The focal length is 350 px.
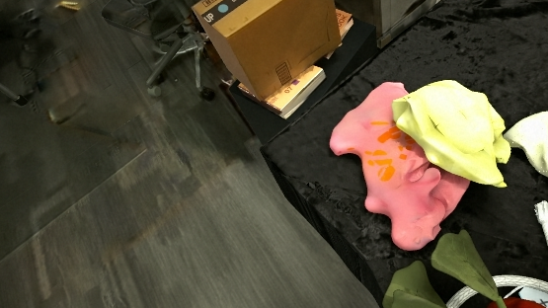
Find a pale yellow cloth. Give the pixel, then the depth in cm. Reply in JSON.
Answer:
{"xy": [475, 129], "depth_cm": 44.2}

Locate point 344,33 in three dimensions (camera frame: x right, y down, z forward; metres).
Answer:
(0.249, -0.421, 1.228)

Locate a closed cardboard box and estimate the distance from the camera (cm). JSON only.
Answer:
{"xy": [279, 19], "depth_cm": 96.0}

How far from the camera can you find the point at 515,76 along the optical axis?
53.5cm

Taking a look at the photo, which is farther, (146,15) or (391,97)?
(146,15)

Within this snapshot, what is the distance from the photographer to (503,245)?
424 millimetres

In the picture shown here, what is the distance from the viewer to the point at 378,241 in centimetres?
47.3

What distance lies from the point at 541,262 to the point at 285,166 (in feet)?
1.20

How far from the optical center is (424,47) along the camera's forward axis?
0.62 m

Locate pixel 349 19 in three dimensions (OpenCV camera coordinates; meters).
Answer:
(0.265, -0.467, 1.222)

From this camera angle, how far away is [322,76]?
1.14m

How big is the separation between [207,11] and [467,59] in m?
0.70

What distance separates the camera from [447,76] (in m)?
0.57

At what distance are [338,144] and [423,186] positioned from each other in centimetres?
14.2

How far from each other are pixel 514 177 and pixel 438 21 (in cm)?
33.0

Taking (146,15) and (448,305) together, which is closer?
(448,305)

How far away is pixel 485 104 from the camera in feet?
1.52

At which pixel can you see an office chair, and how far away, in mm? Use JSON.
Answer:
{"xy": [151, 17], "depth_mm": 1653}

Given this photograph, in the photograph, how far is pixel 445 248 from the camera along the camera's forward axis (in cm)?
36.5

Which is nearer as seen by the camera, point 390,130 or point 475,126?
point 475,126
